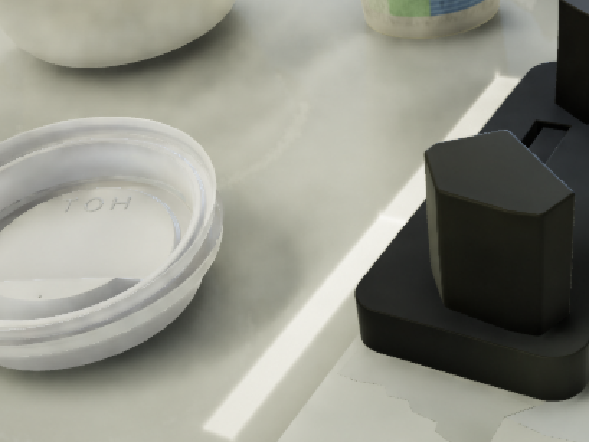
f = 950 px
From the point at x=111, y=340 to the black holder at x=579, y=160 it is 141 mm.
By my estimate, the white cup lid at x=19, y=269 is 288 mm from the camera.
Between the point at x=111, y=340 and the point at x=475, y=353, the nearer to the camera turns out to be the point at x=475, y=353.
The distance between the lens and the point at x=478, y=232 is 207 mm.
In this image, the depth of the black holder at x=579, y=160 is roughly 271 mm.
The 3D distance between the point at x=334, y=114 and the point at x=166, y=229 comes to 96 mm.
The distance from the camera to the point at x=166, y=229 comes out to 291 mm.
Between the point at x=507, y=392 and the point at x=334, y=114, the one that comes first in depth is the point at x=507, y=392.
